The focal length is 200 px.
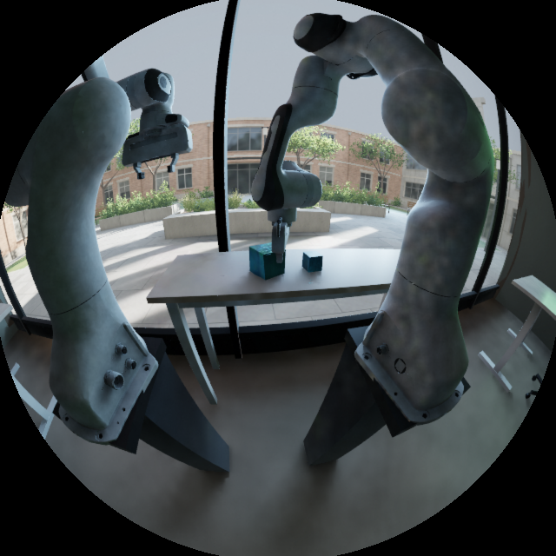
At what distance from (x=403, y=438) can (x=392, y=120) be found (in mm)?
1254

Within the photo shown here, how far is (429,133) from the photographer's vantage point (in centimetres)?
9.1

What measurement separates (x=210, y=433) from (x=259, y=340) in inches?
28.69

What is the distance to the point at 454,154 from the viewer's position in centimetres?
9.4

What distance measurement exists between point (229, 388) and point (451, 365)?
110.4 centimetres

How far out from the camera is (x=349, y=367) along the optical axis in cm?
34.2

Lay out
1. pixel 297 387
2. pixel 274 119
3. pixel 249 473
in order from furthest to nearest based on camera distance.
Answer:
pixel 297 387 → pixel 249 473 → pixel 274 119

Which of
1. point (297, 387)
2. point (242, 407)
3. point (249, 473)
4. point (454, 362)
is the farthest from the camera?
point (297, 387)

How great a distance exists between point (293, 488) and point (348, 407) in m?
0.669

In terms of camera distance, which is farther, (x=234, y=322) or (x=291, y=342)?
(x=291, y=342)

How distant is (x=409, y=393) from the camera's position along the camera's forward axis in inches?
7.42

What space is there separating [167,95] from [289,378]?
1347mm

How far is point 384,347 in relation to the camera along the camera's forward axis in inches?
9.32

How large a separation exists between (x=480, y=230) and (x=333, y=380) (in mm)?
434

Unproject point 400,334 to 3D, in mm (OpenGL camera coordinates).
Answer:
(160, -75, -215)

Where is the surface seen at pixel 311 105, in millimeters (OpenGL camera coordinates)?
(70, 359, -292)

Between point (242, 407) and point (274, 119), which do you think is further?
point (242, 407)

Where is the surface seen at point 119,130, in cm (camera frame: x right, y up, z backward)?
(-15.0, 13.9, -10.3)

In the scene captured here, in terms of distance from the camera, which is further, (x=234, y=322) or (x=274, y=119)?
(x=234, y=322)

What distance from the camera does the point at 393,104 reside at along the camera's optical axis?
101 mm

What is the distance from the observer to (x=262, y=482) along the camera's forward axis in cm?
51.8

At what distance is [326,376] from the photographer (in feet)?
3.532

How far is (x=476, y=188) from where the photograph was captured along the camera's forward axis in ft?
0.439
